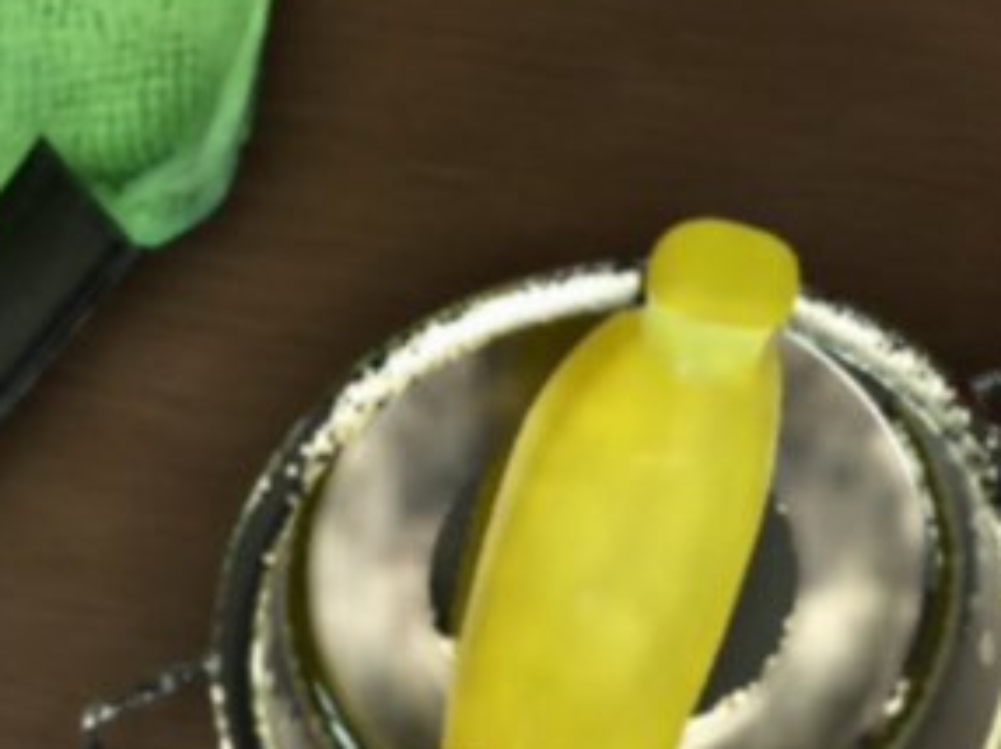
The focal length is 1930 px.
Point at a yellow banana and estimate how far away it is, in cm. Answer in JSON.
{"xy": [691, 411], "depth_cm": 20.8}
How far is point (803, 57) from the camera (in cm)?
22.8
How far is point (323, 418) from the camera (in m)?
0.22
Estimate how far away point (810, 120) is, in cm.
23.1
